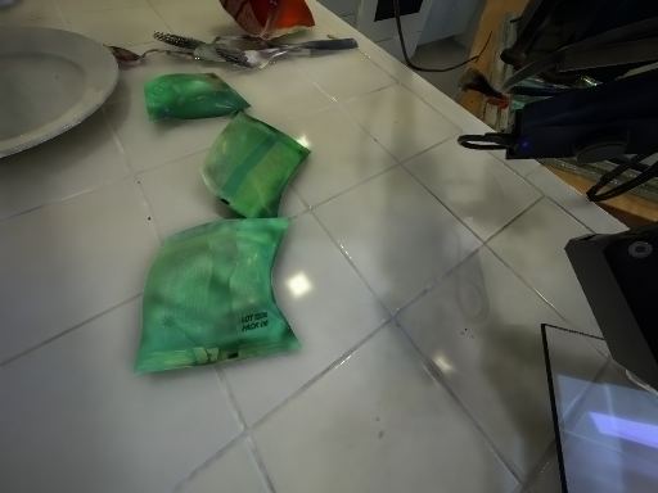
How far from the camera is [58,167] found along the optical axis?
0.199 meters

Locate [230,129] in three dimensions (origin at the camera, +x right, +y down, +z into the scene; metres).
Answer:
(-0.078, -0.093, 0.182)

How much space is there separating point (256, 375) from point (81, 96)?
12.36 inches

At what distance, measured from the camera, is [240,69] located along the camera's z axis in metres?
0.290

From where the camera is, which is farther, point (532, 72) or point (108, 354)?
point (108, 354)

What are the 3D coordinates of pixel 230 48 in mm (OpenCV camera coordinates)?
(-127, -257, 297)

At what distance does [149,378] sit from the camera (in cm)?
13.6

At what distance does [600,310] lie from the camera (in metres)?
0.094

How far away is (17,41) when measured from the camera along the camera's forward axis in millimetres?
244

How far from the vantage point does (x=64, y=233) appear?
17.3cm

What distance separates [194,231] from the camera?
0.562 feet

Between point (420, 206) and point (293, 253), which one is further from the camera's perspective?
point (420, 206)

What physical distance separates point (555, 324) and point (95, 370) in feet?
1.022

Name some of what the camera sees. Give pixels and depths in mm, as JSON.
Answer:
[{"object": "metal utensil", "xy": [251, 60], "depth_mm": 293}, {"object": "green packet", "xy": [189, 276], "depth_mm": 141}, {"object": "metal spoon", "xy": [129, 55], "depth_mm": 276}]

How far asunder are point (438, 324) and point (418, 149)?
0.601 ft

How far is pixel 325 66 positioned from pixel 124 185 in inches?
11.09

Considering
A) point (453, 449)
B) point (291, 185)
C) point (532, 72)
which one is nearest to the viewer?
point (532, 72)

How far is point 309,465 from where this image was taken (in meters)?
0.125
